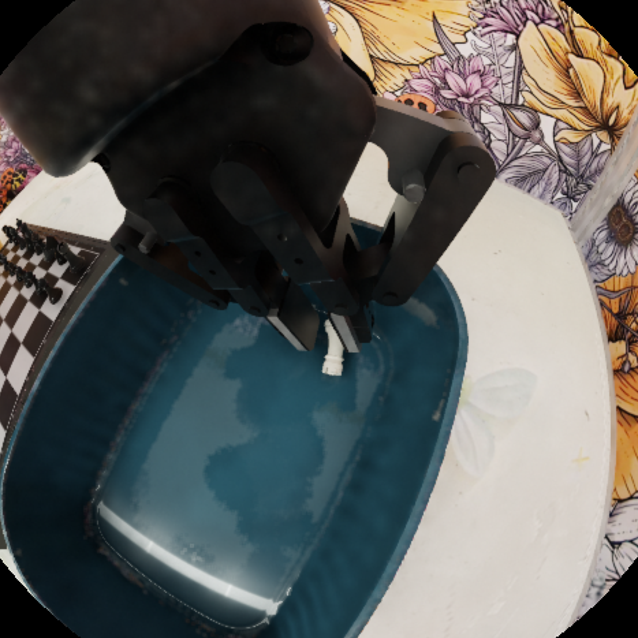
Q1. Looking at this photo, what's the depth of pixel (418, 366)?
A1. approx. 0.123 m

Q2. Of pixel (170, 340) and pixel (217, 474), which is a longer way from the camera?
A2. pixel (170, 340)

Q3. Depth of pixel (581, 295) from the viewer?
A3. approx. 0.186 m

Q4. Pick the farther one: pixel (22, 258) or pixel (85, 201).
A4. pixel (85, 201)

